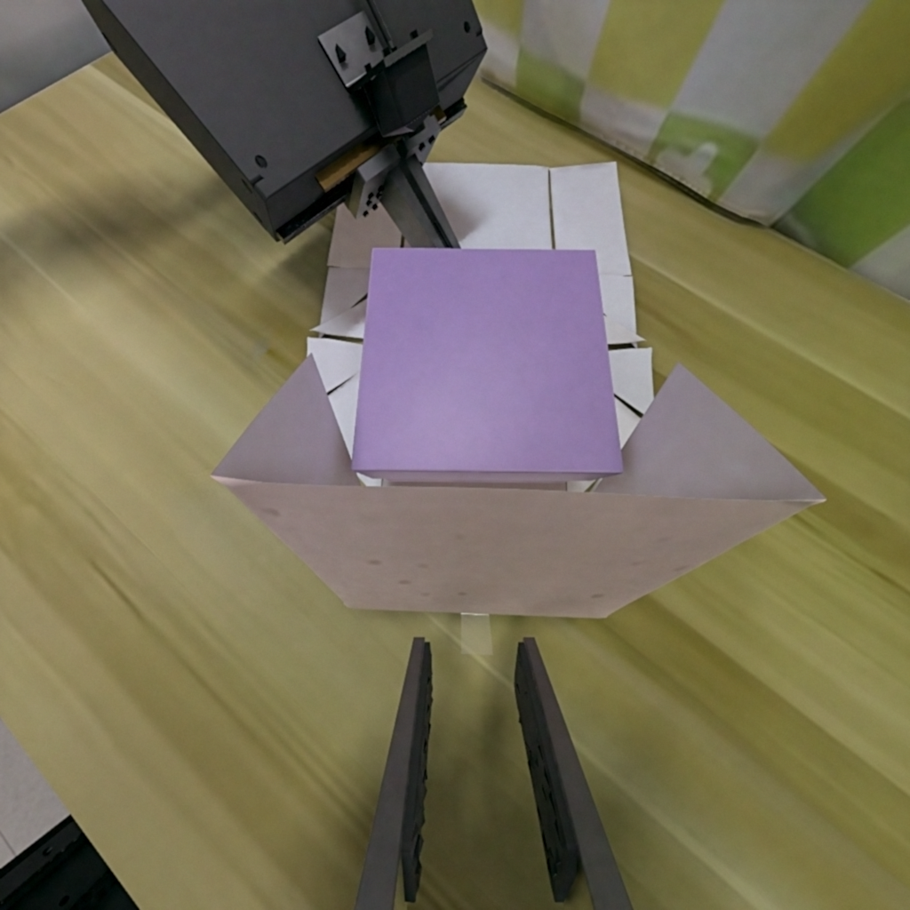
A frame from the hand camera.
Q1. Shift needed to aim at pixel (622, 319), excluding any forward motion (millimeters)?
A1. 120 to the right and 142 up

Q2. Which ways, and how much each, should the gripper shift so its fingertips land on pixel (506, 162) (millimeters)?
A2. 41 to the right, 289 up and 241 forward

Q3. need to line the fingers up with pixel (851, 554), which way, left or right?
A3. right

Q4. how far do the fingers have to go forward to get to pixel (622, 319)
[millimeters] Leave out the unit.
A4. 150

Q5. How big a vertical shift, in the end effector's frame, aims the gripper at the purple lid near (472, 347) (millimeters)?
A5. 115 up

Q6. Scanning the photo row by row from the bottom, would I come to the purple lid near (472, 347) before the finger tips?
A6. no

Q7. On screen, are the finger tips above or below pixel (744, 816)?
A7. above

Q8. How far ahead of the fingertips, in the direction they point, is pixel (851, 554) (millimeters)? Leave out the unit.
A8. 70

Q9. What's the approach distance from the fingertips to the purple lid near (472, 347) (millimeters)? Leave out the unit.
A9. 65

